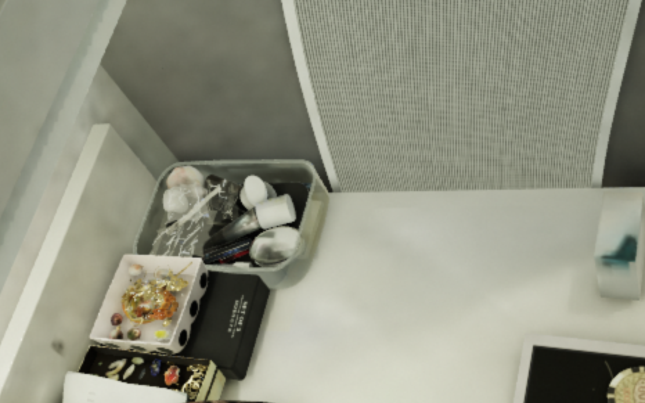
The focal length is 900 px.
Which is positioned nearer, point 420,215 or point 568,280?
point 568,280

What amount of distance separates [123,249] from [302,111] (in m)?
0.275

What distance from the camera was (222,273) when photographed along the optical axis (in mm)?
1009

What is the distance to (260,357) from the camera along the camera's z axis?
971mm

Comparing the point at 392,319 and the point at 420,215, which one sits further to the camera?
the point at 420,215

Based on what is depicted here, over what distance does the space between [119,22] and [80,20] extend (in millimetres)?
426

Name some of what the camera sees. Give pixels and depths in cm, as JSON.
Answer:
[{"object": "plastic organizer", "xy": [312, 215], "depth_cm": 101.9}, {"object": "round token", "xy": [630, 388], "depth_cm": 78.4}]

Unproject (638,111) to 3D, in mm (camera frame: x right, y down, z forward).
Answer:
(304, -87, 868)

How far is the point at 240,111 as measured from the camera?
1.008m

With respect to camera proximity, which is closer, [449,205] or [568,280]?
[568,280]

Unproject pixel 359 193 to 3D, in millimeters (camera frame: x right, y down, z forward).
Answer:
(43, -10, 1053)

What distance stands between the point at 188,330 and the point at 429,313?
0.851ft

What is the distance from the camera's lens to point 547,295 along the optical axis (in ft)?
2.952

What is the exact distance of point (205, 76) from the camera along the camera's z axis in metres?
0.966

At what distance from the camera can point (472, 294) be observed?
928 mm

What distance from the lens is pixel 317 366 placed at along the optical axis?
37.07 inches

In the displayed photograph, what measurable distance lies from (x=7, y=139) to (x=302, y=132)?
58.3 centimetres

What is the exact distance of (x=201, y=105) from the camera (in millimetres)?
1017
